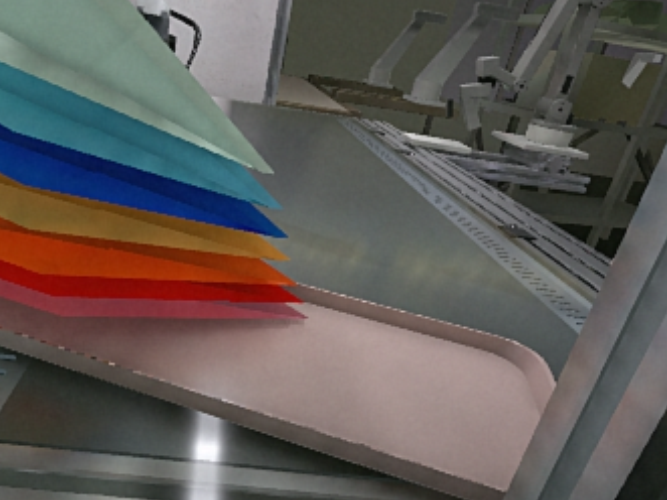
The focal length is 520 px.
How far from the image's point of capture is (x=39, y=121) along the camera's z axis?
212 millimetres

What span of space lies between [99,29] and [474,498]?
10.31 inches

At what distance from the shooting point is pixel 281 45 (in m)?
1.214

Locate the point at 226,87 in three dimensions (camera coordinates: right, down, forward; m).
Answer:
(-0.281, -0.402, 1.253)

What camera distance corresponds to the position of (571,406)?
0.470 ft

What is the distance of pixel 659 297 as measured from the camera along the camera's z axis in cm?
13.3

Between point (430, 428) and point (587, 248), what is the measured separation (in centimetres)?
43.0

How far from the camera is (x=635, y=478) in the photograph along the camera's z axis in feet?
0.410

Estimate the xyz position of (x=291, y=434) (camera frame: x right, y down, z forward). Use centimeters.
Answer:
(-2.0, 7.5, 20.9)

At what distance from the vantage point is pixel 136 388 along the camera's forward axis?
0.700 feet

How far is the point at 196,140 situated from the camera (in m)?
0.246

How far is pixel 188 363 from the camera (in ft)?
0.785

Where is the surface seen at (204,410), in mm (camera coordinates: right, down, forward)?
(-57, 68, 212)

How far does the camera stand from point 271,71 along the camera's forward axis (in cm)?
123.1
